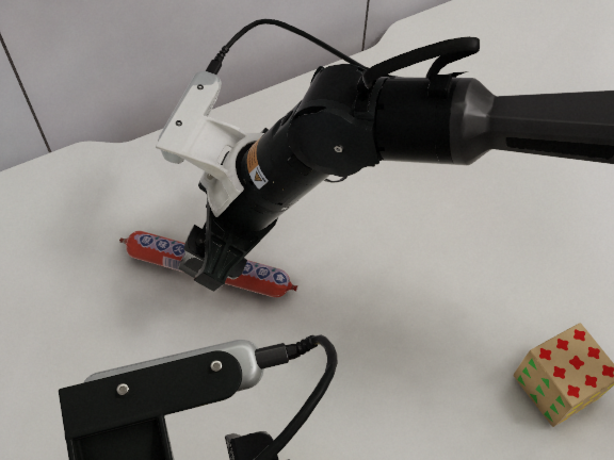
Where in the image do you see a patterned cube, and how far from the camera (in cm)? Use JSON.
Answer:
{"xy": [556, 366], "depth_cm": 62.3}

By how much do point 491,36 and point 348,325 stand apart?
0.43 m

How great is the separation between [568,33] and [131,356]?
0.65 m

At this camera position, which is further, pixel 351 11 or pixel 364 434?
pixel 351 11

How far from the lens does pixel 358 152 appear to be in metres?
0.50

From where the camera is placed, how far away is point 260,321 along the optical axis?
0.70 metres

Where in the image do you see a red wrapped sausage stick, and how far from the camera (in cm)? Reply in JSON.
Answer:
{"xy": [154, 252], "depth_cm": 70.9}

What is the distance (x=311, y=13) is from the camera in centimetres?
84.1

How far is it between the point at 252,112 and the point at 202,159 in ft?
0.92

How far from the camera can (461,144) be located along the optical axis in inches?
18.34

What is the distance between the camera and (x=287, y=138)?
1.726 ft

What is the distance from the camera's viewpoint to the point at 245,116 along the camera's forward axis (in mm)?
834

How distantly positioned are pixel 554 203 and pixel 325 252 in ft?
0.82

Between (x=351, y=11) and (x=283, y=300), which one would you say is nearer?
(x=283, y=300)

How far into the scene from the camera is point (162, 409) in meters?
0.35

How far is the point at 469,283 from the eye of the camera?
727 millimetres

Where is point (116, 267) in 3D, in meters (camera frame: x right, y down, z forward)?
(-0.188, 0.037, 0.728)

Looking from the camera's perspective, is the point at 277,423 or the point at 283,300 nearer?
the point at 277,423

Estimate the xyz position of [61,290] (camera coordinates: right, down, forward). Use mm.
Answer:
(-238, 58, 714)
